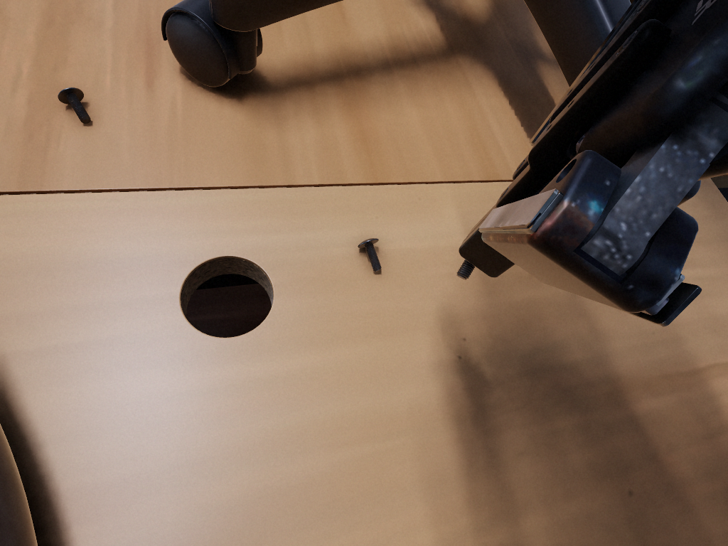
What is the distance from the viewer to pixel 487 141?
1.169 ft

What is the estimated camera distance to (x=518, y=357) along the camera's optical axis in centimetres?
26.2

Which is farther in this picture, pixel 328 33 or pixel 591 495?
pixel 328 33

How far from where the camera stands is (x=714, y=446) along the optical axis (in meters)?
0.269

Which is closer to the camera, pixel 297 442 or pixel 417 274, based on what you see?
pixel 297 442

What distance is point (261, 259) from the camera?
0.247 metres

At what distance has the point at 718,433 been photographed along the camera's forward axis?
27.5 cm

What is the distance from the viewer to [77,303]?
0.209 meters

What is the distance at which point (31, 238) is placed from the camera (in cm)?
21.8

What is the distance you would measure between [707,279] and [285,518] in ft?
1.296

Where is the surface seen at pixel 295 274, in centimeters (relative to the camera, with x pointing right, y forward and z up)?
(-4.4, 24.8, -0.1)

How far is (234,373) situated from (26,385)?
3.73 inches

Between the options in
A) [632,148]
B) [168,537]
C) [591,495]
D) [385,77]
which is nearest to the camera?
[632,148]

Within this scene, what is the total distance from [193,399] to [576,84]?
0.214 m

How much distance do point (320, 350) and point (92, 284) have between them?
131 mm

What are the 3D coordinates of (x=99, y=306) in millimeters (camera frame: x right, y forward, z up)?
(-143, 211, -18)

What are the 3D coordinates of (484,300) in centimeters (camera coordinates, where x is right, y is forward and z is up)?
(8.5, 27.6, -1.9)

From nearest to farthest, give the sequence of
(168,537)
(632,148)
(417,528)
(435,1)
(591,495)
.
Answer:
(632,148) < (168,537) < (417,528) < (591,495) < (435,1)

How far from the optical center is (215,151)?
0.276 m

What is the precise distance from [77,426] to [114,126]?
0.634ft

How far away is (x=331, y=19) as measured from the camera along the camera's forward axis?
1.248ft

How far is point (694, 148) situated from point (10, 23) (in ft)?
1.347

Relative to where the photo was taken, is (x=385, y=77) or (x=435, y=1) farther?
(x=435, y=1)
